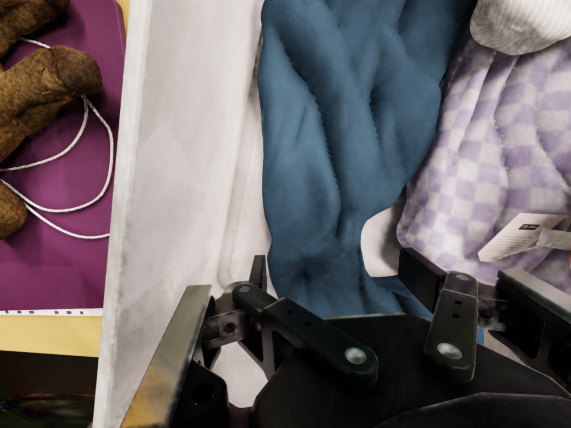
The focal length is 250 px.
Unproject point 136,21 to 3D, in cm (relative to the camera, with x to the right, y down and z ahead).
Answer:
(-4.4, -5.7, 7.3)

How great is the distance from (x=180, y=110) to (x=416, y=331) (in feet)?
0.411

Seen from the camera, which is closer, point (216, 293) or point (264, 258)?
point (264, 258)

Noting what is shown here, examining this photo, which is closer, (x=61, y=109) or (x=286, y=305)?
(x=286, y=305)

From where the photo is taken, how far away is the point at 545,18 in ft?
0.437

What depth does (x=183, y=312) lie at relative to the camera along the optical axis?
0.091 m

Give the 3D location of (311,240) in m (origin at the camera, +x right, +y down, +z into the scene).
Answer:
(0.021, 0.021, 0.202)

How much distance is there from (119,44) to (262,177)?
17.1 cm

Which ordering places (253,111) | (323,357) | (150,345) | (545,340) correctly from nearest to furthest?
(323,357), (545,340), (150,345), (253,111)

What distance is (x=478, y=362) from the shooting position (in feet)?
0.236

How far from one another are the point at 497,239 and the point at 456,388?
5.14 inches

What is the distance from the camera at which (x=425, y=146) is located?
18.6 cm

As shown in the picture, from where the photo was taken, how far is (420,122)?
0.178 m

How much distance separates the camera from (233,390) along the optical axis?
161 mm

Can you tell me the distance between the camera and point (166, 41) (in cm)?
8.6

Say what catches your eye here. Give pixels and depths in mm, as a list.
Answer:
- brown plush animal (42, 78): 179 mm
- white cable (107, 182): 236 mm

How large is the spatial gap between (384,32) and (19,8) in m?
0.274

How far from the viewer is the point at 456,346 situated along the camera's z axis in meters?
0.070
